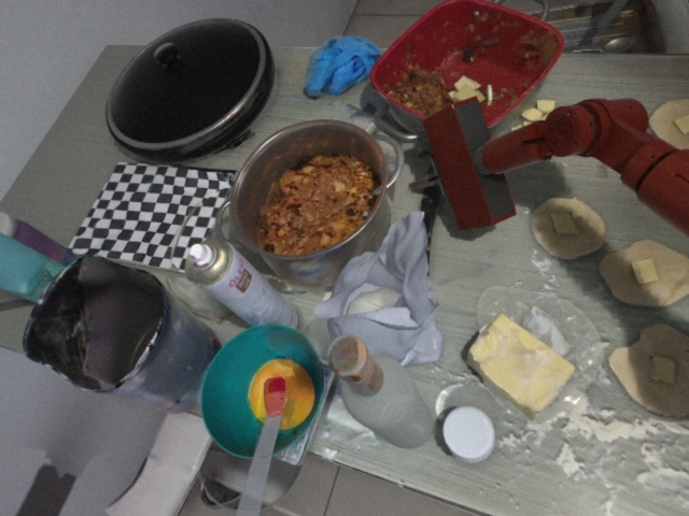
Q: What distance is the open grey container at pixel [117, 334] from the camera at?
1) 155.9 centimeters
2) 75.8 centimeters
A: 2
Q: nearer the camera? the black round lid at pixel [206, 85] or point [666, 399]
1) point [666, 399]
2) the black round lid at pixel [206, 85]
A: 1
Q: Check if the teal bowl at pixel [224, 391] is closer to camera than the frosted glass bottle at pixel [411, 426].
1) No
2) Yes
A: 1
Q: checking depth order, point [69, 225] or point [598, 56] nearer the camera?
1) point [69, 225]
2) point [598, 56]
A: 2
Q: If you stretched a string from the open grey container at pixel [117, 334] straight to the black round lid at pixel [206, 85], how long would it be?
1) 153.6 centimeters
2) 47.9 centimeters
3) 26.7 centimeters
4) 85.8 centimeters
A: 2
